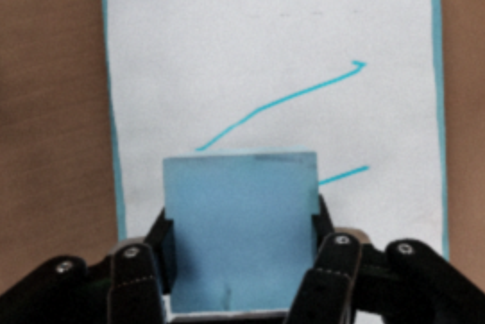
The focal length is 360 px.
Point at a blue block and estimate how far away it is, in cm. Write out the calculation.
Position in the image: (271, 213)
Edges: (239, 148), (246, 311)
Size in the image = √((246 - 239)² + (311 - 148)²) = 163 px
Real size ≈ 6.3 cm
Depth = focal length × real size / size in the image = 360 × 6.3 / 163 = 13.9 cm
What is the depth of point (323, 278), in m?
0.092
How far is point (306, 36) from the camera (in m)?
0.232
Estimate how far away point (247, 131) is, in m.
0.236
